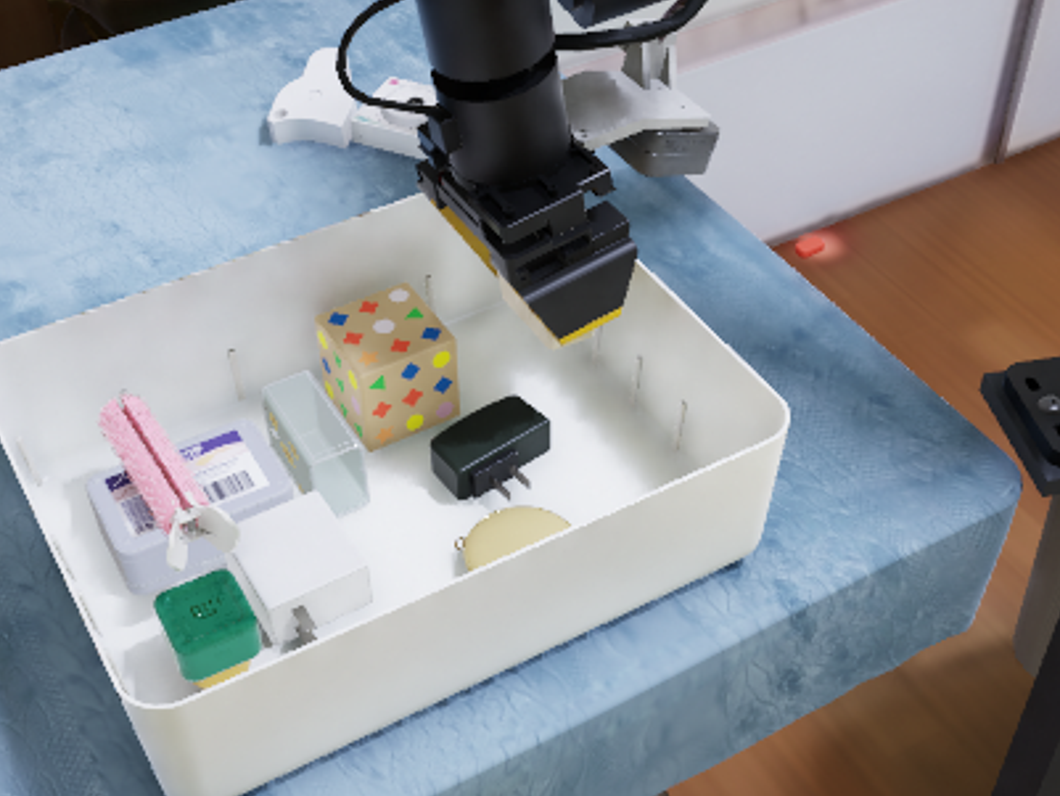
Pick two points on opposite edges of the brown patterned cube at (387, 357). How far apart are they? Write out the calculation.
Real span ≈ 7.7 cm
Endpoints: (364, 297), (417, 433)
Span in the image = √((417 − 364)² + (433 − 297)²) = 146 px
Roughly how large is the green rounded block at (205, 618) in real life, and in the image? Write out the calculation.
Real span ≈ 4.3 cm
Endpoints: (190, 582), (227, 668)
Span in the image = √((227 − 190)² + (668 − 582)²) = 94 px
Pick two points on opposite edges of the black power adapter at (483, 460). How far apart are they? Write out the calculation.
Real span ≈ 6.4 cm
Endpoints: (444, 485), (549, 419)
Span in the image = √((549 − 444)² + (485 − 419)²) = 124 px
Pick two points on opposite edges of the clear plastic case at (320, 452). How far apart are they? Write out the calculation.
Real span ≈ 7.8 cm
Endpoints: (274, 383), (358, 510)
Span in the image = √((358 − 274)² + (510 − 383)²) = 152 px
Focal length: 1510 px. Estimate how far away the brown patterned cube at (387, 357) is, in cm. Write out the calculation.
Distance from the camera = focal length × real span ÷ span in the image = 1510 × 7.7 ÷ 146 = 79.6 cm
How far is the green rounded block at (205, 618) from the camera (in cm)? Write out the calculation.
Distance from the camera = focal length × real span ÷ span in the image = 1510 × 4.3 ÷ 94 = 69.1 cm
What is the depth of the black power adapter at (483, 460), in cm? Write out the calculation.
Distance from the camera = focal length × real span ÷ span in the image = 1510 × 6.4 ÷ 124 = 77.9 cm
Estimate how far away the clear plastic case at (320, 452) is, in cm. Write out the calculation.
Distance from the camera = focal length × real span ÷ span in the image = 1510 × 7.8 ÷ 152 = 77.5 cm
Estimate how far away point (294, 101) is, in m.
1.00
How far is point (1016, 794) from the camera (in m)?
1.04
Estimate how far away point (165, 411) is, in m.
0.81
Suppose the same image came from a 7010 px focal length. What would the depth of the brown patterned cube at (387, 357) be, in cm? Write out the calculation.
Distance from the camera = focal length × real span ÷ span in the image = 7010 × 7.7 ÷ 146 = 369.7 cm
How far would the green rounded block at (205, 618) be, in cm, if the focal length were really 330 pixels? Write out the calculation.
Distance from the camera = focal length × real span ÷ span in the image = 330 × 4.3 ÷ 94 = 15.1 cm
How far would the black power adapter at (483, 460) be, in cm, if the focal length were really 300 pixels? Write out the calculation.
Distance from the camera = focal length × real span ÷ span in the image = 300 × 6.4 ÷ 124 = 15.5 cm
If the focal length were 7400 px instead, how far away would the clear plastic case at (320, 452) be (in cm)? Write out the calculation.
Distance from the camera = focal length × real span ÷ span in the image = 7400 × 7.8 ÷ 152 = 379.7 cm
